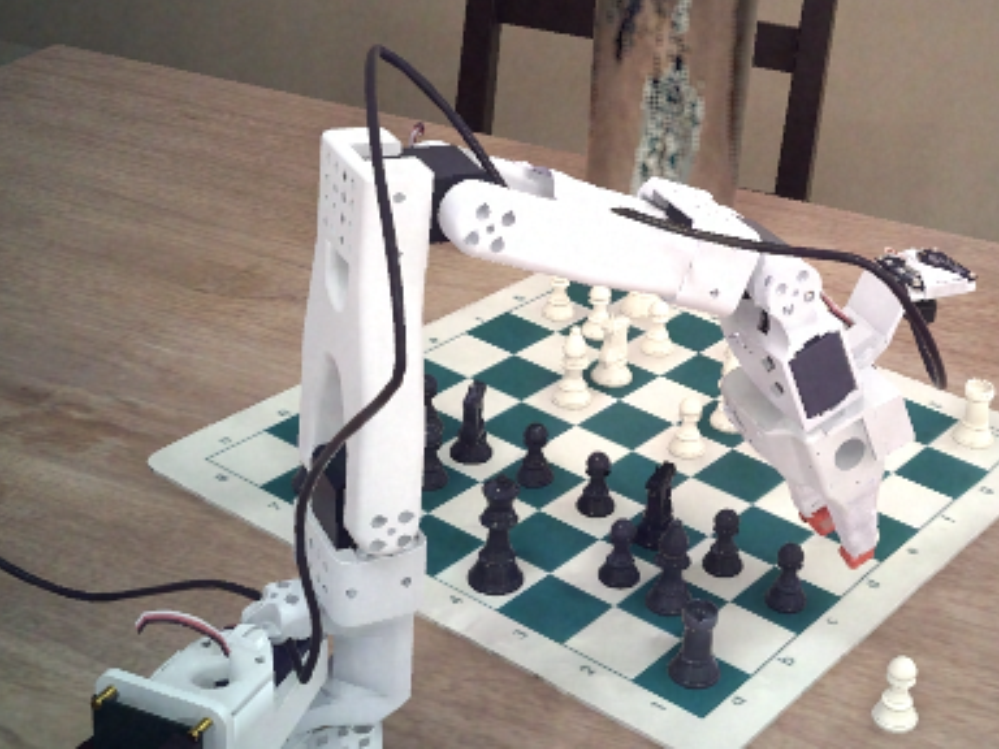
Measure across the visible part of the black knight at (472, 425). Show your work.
Actual size ~ 4.3 cm
Endpoints: (472, 382), (472, 465)
Size in the image = 465 - 382 = 83 px
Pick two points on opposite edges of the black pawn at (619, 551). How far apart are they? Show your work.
Actual size ~ 3.4 cm
Endpoints: (619, 520), (619, 590)
Size in the image = 590 - 520 = 70 px
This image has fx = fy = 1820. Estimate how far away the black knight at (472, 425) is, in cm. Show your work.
Distance = focal length * actual size / size in the image = 1820 * 4.3 / 83 = 94.3 cm
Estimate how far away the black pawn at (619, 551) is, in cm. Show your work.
Distance = focal length * actual size / size in the image = 1820 * 3.4 / 70 = 88.4 cm
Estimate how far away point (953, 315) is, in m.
1.158
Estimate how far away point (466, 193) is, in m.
0.615
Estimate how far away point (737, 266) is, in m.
0.688
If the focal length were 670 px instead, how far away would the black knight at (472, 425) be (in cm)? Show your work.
Distance = focal length * actual size / size in the image = 670 * 4.3 / 83 = 34.7 cm
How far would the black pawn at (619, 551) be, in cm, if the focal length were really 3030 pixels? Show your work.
Distance = focal length * actual size / size in the image = 3030 * 3.4 / 70 = 147.2 cm
